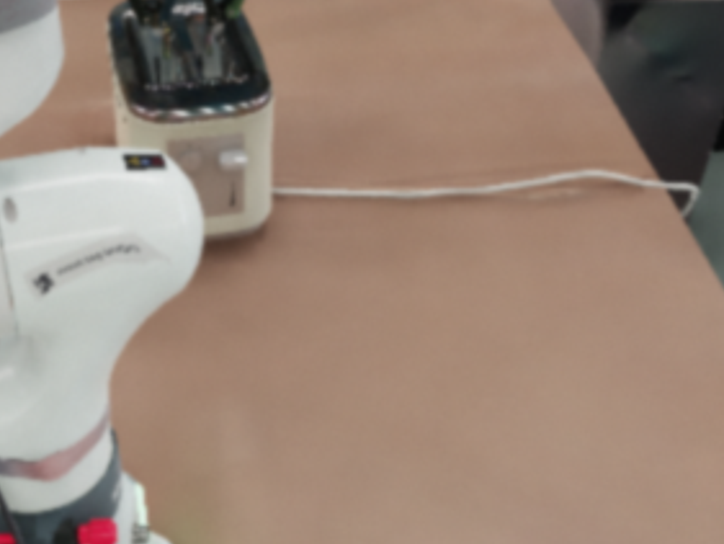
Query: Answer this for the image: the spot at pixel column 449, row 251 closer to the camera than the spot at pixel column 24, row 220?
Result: Nope
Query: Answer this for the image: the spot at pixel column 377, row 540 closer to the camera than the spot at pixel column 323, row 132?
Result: Yep
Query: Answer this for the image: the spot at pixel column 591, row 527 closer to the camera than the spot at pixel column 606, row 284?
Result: Yep
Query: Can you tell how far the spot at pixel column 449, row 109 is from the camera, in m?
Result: 1.53
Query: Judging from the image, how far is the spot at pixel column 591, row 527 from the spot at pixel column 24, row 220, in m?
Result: 0.59
